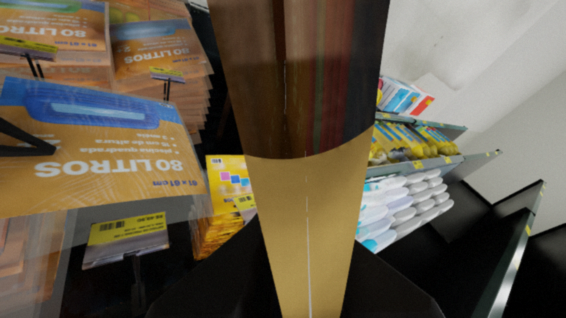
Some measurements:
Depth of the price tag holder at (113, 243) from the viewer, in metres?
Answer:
0.233 m
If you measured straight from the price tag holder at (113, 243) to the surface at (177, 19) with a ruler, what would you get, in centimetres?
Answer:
80.6 cm
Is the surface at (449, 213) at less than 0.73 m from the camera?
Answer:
nope
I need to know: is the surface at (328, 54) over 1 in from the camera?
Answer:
yep
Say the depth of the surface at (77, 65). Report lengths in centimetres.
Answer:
51.1 cm
